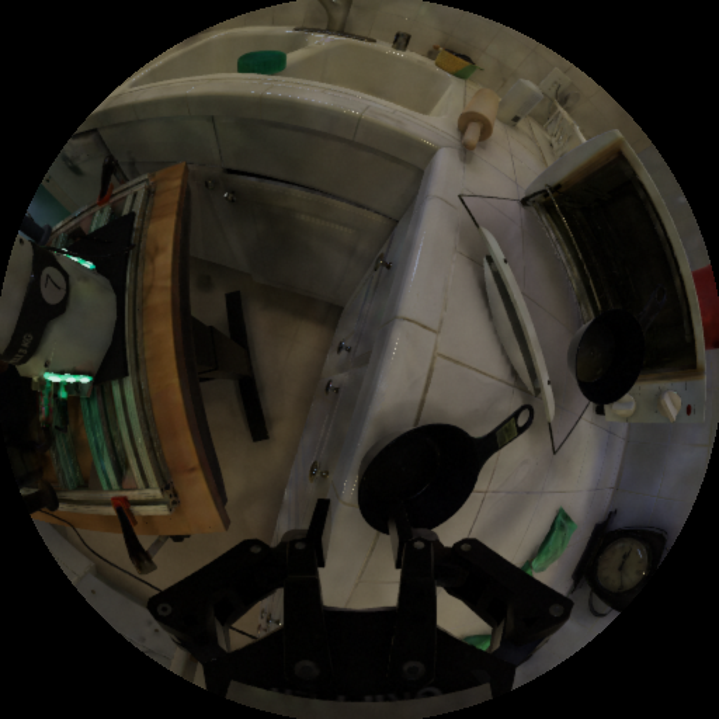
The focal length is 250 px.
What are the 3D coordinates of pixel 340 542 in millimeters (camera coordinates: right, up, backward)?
(-16, -150, -168)

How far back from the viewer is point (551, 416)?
7.40 inches

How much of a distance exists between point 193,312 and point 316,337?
0.604 m

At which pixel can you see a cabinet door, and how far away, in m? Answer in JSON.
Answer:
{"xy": [329, 267], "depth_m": 0.719}

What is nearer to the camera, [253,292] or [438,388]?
[438,388]

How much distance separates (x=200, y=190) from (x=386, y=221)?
19.42 inches

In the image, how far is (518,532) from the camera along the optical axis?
0.702 feet

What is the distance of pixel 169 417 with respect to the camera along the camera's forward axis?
0.249 m

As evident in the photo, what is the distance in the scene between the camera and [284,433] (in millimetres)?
1022

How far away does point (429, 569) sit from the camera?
2.59 inches

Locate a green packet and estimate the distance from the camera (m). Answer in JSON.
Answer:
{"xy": [551, 546], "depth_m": 0.205}

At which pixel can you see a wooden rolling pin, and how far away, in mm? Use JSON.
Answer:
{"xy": [476, 129], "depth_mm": 225}

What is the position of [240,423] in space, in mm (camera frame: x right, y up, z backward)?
(-513, -276, -980)

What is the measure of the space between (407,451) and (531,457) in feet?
0.547

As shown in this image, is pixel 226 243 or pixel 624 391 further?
pixel 226 243

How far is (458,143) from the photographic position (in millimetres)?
260

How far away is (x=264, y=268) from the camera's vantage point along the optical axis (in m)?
0.825

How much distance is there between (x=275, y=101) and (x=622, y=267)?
2.105ft

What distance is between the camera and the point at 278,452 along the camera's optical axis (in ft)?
3.299

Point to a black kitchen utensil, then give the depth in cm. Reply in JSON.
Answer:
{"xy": [434, 486], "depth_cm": 18.4}

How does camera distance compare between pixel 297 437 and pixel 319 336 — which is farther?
pixel 319 336
